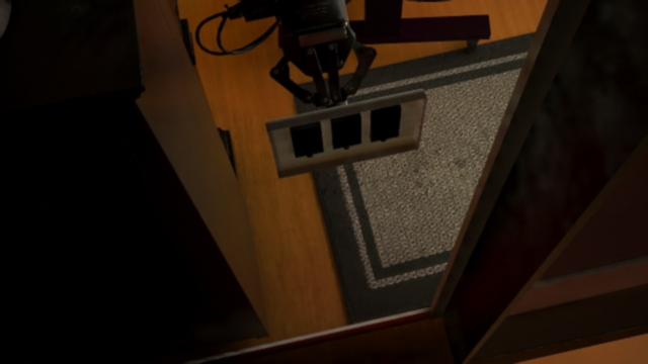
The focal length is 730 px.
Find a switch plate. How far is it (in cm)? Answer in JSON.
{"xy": [328, 146], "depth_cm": 86.0}
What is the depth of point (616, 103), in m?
0.667
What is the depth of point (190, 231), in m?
1.096
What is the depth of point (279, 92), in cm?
220.1
